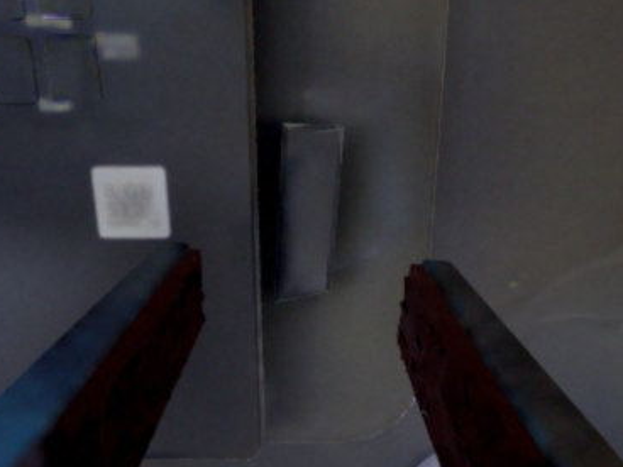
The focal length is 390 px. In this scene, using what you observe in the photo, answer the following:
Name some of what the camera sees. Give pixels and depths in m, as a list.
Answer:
- rectangular block (315,168): 0.105 m

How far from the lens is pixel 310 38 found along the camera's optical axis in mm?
106

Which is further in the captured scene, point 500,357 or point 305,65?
point 305,65

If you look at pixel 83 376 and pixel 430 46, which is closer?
pixel 83 376

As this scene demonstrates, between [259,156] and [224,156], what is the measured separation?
0.67 inches

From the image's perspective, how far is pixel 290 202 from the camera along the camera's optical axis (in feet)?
0.352

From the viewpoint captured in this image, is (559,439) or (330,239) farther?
(330,239)

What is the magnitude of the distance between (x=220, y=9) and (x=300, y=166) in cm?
4.2

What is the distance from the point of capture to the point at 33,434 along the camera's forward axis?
31 millimetres

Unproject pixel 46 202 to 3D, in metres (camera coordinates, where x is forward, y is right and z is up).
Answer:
(0.099, -0.069, 0.008)

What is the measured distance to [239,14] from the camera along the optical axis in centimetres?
9.0

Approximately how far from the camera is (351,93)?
10.9 centimetres

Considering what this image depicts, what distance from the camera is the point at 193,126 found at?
0.313ft

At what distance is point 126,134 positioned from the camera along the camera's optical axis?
0.314 ft

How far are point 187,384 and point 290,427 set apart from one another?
0.138 feet

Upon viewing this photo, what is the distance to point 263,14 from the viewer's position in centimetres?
10.4

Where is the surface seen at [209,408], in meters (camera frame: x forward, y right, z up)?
(0.113, -0.030, -0.051)

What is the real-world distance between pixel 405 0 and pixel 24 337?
0.140 meters
